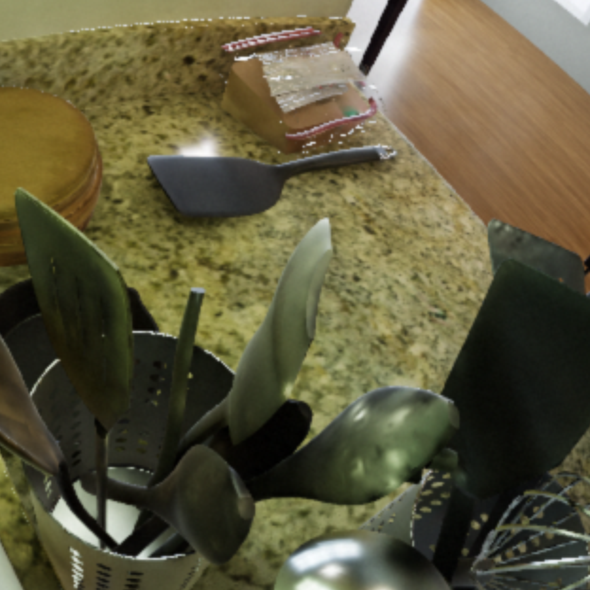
> Which of these is closer to the viewer: the silver wire whisk located at (485, 566) or the plastic bag package located at (320, 80)? Answer in a sentence.
The silver wire whisk is in front.
> What depth would a depth sensor at the camera report for the surface at (29, 184) (cm)? Tell me briefly.
About 49 centimetres from the camera.
> For this photo, is the surface at (129, 104) or the surface at (507, 468) closer to the camera? Answer in a sentence.
The surface at (507, 468) is nearer the lens.
> How far is the surface at (14, 309) from me, looking through this camera (cm)? Tell me briefly.
Looks like 48 centimetres.
> What's the straight distance from the surface at (365, 570) over to the silver wire whisk located at (485, 566) (cm)? Tell me briefly.
Approximately 17 centimetres.
